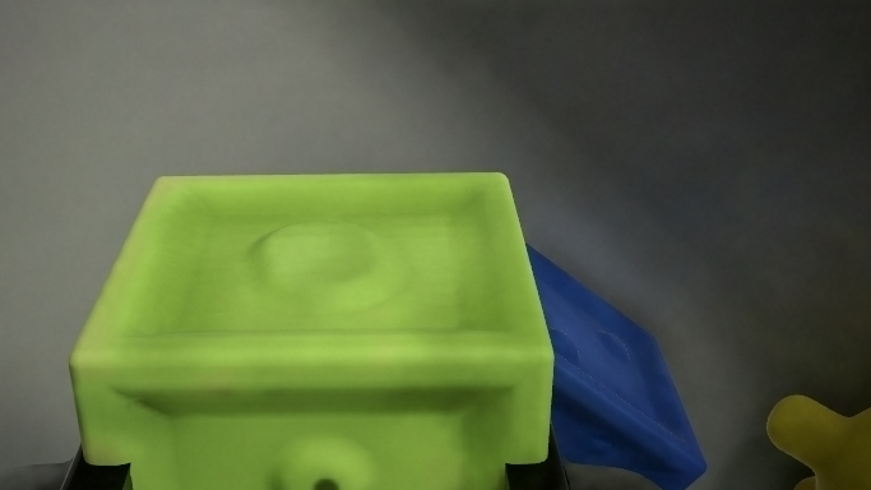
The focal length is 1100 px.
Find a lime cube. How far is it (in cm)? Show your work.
Pixel: (399, 343)
Edge pixels: (69, 361), (553, 361)
Apparent span = 553 − 69 = 484 px
True span ≈ 5.3 cm
Distance from the camera = focal length × true span / apparent span = 1100 × 5.3 / 484 = 12.0 cm
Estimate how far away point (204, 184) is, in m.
0.164
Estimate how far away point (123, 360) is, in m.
0.121
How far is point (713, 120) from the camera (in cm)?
25.2
